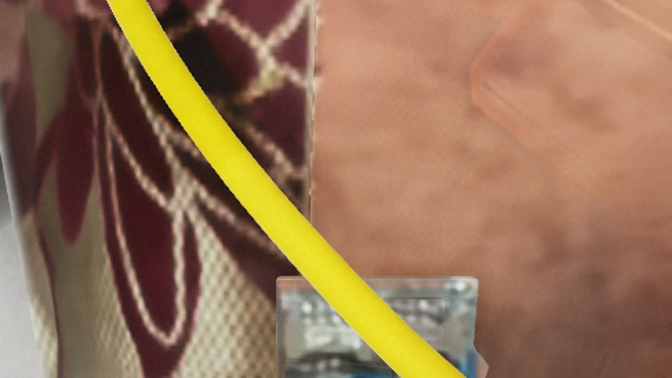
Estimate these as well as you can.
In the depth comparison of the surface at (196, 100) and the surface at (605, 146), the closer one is the surface at (196, 100).
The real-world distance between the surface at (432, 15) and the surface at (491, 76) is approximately 1.6 cm.
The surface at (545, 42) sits 18.5 cm from the camera.
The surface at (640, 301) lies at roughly 19.4 cm from the camera.
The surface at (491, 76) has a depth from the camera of 18.6 cm.
